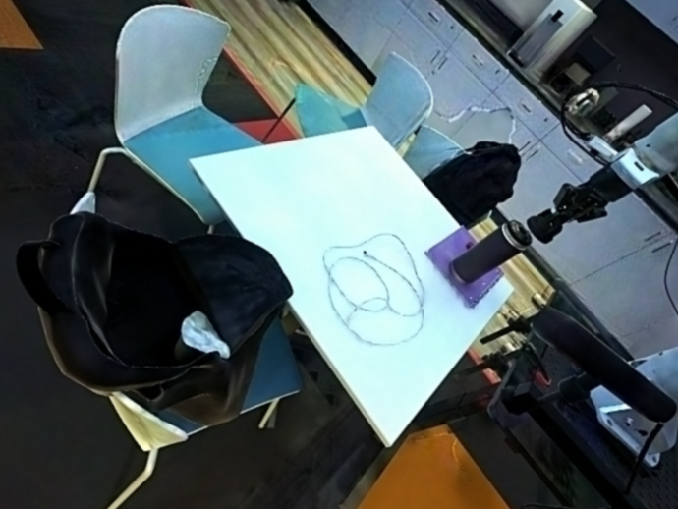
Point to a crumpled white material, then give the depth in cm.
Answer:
(188,345), 57.7 cm

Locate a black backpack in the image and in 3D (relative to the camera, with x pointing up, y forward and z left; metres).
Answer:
[132,291], at (-0.068, 0.677, 0.382)

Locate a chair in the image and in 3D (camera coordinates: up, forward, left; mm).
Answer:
[173, 85], at (564, 1224, 555)

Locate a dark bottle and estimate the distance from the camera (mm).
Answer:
[497,242], 985 mm

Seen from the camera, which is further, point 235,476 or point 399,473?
point 399,473

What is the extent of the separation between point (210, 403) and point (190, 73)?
1079 mm

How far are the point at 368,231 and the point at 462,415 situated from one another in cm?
61.6

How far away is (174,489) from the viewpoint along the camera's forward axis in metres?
1.11

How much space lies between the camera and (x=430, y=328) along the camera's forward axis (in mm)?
958

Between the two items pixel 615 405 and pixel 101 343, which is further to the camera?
pixel 615 405

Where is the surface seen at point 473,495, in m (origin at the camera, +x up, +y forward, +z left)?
(-1.014, 1.605, -0.562)

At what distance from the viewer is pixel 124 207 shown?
4.984 ft

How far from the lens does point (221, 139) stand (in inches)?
52.42

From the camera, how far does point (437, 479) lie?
5.132 feet

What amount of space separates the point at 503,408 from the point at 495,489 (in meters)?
1.20

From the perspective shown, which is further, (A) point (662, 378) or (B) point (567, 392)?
(A) point (662, 378)

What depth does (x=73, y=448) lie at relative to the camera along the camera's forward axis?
1.04 meters

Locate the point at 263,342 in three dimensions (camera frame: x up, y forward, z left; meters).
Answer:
(-0.231, 0.981, 0.199)

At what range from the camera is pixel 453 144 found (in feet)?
4.93

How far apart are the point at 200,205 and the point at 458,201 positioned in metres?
0.91

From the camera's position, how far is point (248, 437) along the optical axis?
1.29m
